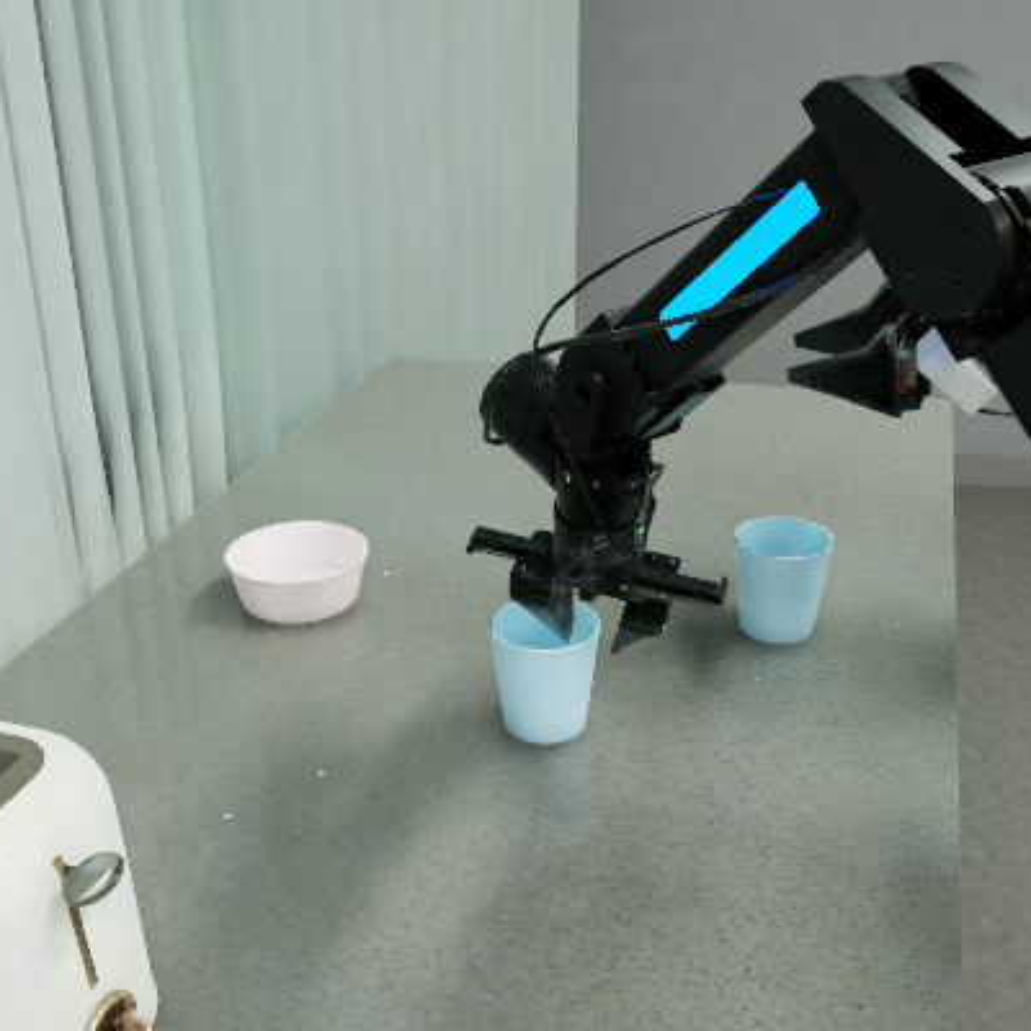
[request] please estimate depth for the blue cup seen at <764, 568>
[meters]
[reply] about 1.063 m
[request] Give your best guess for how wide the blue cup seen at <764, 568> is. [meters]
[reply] about 0.068 m
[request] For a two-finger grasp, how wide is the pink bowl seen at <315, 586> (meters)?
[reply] about 0.109 m
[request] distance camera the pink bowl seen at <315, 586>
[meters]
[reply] about 1.115 m
